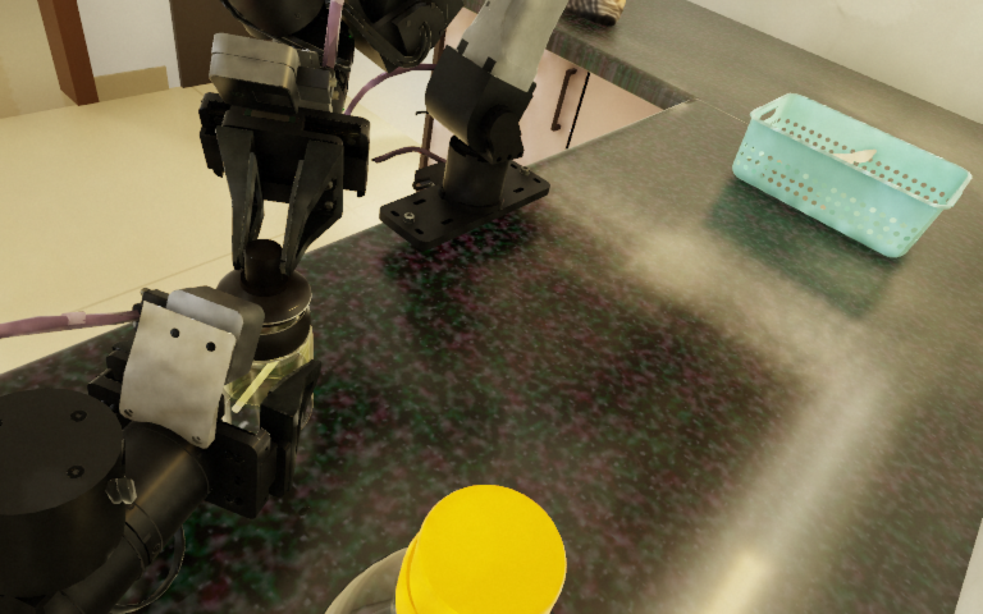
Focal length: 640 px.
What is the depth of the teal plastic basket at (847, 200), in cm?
75.3
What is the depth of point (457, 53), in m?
0.568
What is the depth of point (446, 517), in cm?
12.4
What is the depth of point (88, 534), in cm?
24.6
